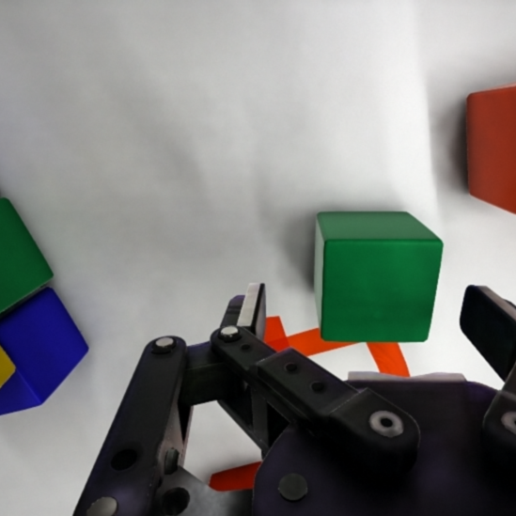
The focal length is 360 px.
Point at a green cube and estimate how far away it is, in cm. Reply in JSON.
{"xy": [353, 264], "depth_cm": 15.1}
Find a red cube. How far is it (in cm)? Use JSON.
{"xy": [512, 132], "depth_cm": 13.9}
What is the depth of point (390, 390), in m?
0.090
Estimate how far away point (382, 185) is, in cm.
18.7
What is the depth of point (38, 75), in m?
0.169
